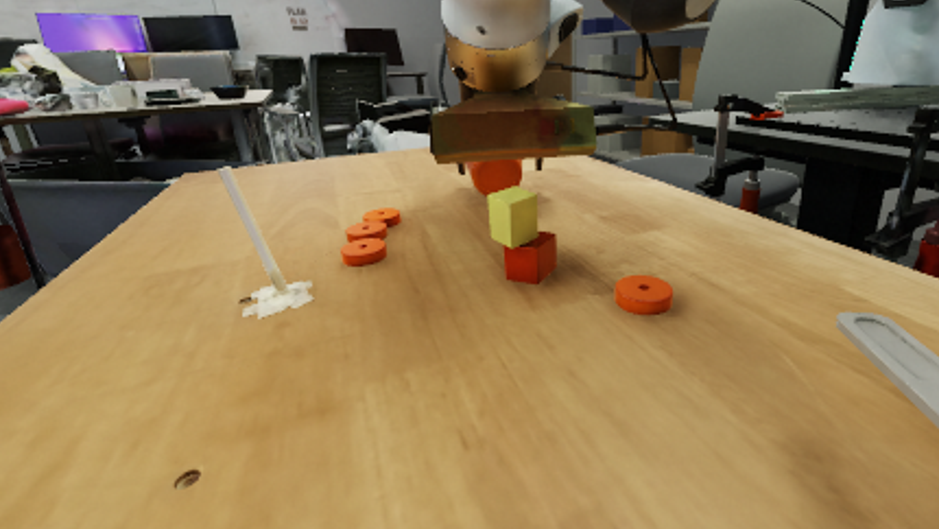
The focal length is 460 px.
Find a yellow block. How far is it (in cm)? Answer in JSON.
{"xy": [505, 224], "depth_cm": 31.8}
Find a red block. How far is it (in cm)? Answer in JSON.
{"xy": [531, 267], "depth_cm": 32.6}
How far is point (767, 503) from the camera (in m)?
0.166
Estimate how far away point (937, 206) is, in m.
0.415
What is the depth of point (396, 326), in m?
0.287
